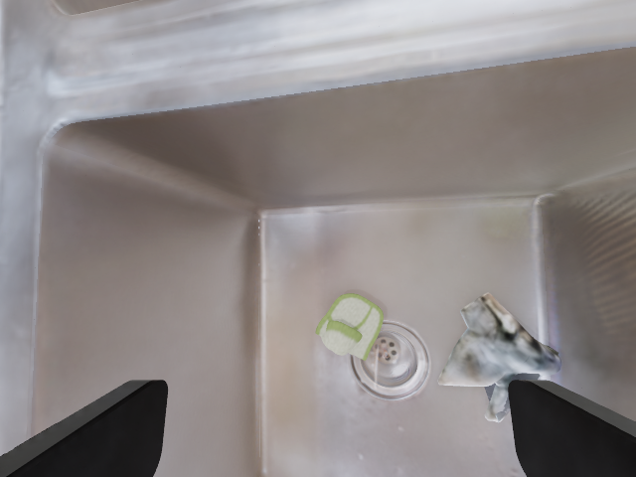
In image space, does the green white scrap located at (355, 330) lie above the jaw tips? Yes
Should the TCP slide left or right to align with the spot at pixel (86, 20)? left
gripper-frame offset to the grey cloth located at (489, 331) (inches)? 8.7 to the right / 1.8 down / 8.6 forward
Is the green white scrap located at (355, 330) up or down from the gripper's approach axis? down
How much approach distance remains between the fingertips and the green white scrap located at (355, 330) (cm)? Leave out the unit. 23.7
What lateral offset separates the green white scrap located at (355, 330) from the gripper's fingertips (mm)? 47 to the right
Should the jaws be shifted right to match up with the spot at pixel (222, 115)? No
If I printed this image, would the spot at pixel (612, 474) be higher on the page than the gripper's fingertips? No
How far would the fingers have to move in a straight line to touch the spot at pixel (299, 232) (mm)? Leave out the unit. 270
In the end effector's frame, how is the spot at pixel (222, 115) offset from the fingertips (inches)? 2.0 to the left / 4.2 up / 0.9 forward
